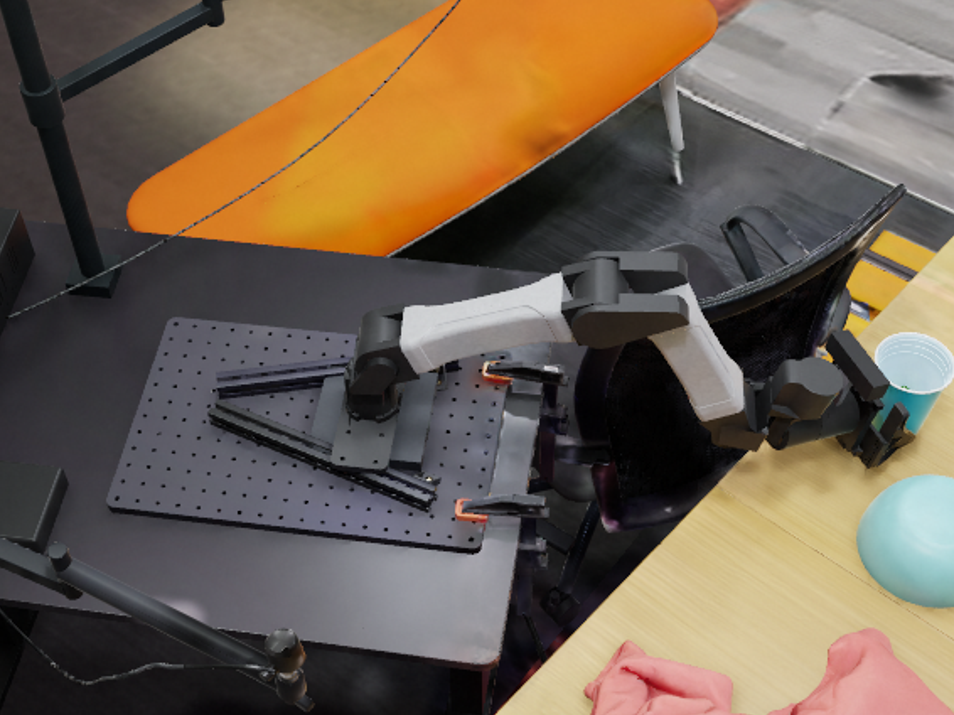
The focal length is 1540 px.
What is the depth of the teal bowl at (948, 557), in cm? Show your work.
Actual size ≈ 15.8 cm
Edges: (929, 474), (929, 606)
Apparent size = 606 − 474 = 132 px
Depth = focal length × actual size / apparent size = 1540 × 15.8 / 132 = 184.3 cm
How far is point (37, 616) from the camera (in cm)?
268.8
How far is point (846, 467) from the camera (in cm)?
191.2
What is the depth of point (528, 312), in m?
1.697
